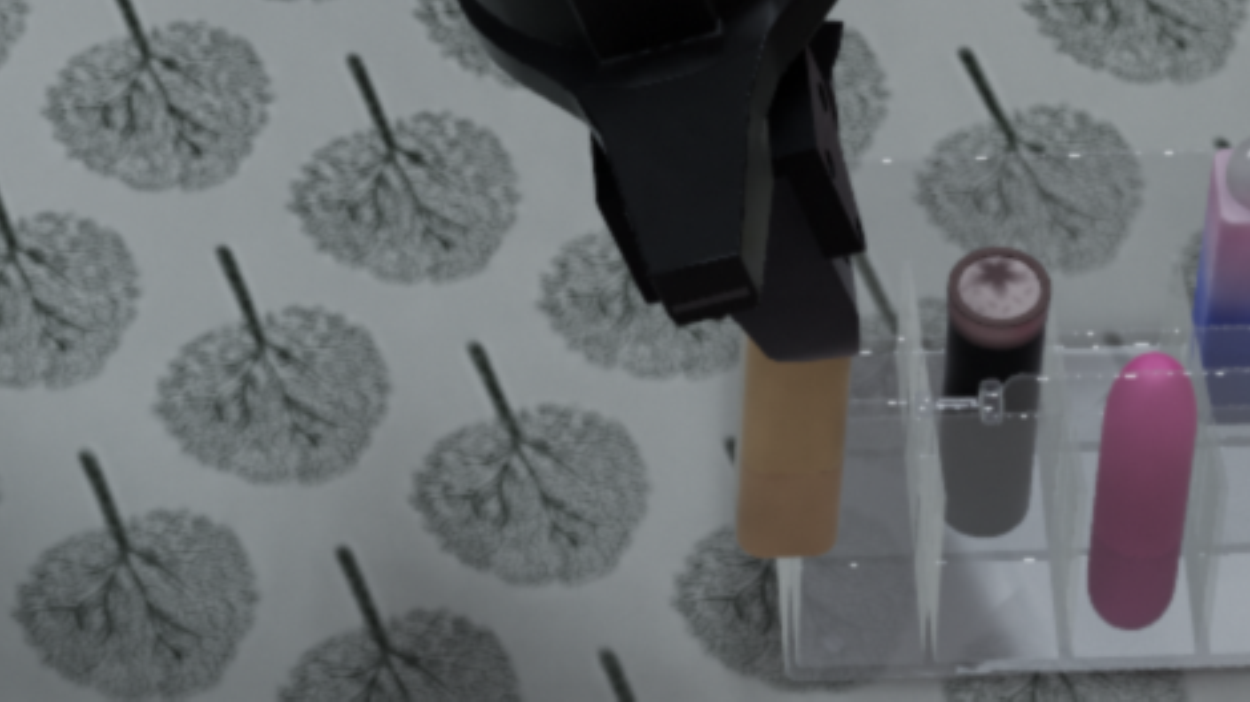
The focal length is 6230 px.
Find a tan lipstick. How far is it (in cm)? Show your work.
Location: (775, 514)
Endpoints: (734, 491), (840, 496)
Size in pixels = √((840 - 734)² + (496 - 491)²) = 106 px
Physical size ≈ 2.0 cm
Distance from the camera = focal length · physical size / size in pixels = 6230 · 2.0 / 106 = 117.5 cm
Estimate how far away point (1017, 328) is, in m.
1.270
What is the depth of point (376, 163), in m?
1.395
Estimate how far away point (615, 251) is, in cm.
137.9
